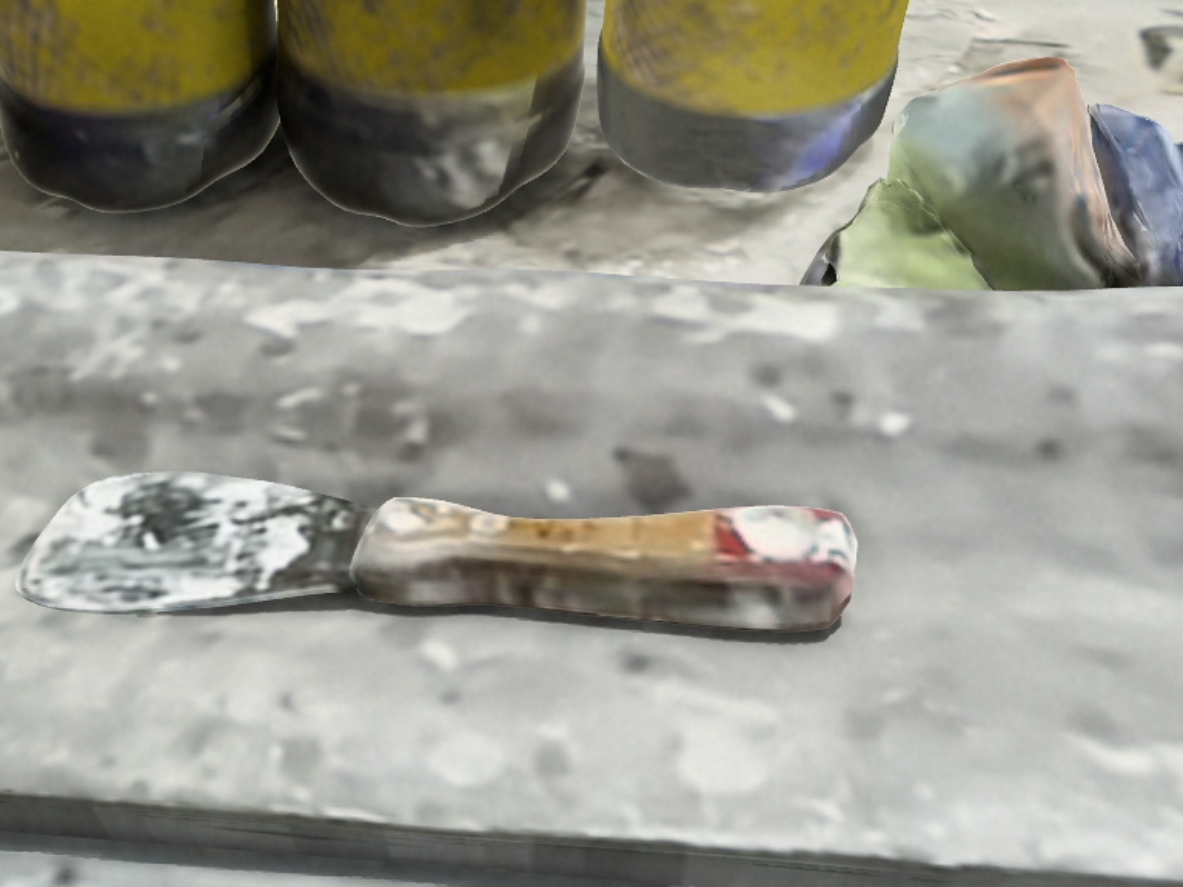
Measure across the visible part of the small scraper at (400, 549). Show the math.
Actual span ≈ 19.5 cm
Opposite edges: (37, 539), (856, 562)
Apparent span = √((856 - 37)² + (562 - 539)²) = 819 px
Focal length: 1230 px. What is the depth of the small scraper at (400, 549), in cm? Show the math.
Distance = focal length × actual span / apparent span = 1230 × 19.5 / 819 = 29.3 cm
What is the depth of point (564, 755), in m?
0.254
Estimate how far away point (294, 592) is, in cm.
28.3
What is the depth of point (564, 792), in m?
0.249
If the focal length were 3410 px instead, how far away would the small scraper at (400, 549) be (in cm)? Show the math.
Distance = focal length × actual span / apparent span = 3410 × 19.5 / 819 = 81.2 cm
